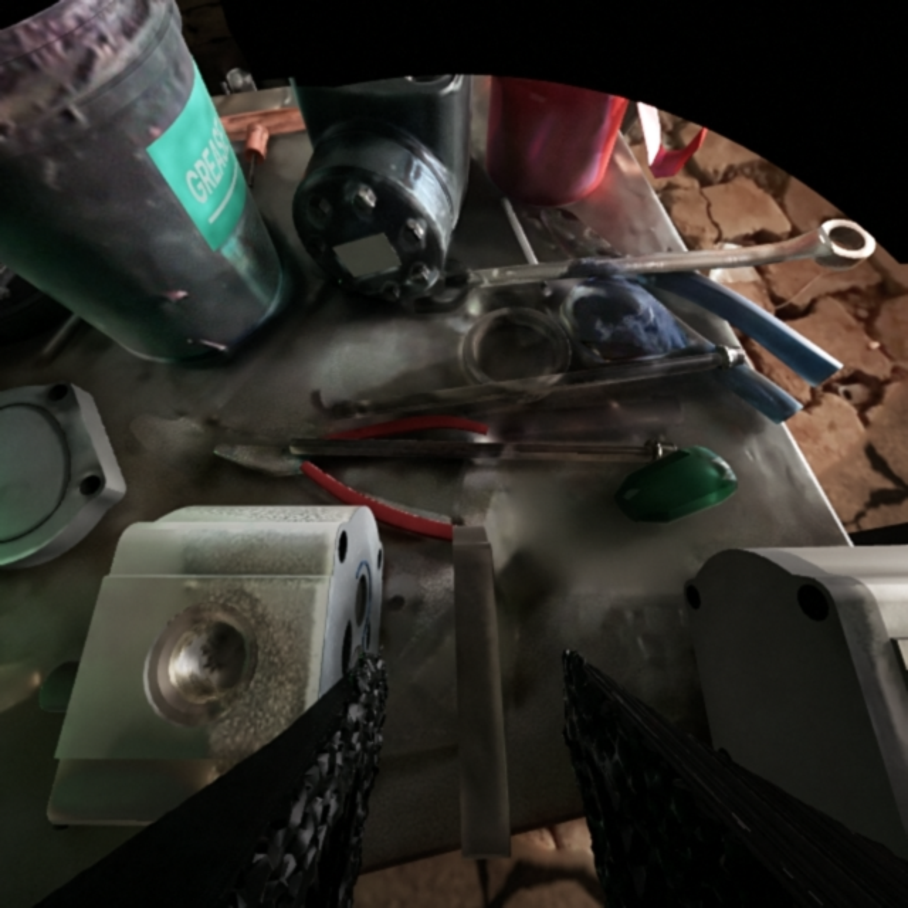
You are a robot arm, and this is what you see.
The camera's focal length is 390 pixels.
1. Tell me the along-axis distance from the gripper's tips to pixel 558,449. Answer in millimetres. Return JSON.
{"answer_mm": 122}
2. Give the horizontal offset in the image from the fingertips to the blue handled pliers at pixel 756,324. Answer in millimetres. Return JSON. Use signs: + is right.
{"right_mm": 170}
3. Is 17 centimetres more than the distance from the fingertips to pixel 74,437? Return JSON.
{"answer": false}
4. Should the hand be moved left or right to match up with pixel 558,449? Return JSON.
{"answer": "right"}
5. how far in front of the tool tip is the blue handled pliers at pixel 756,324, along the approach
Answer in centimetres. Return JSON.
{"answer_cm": 15.9}
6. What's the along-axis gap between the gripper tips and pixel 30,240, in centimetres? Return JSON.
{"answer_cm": 8.6}
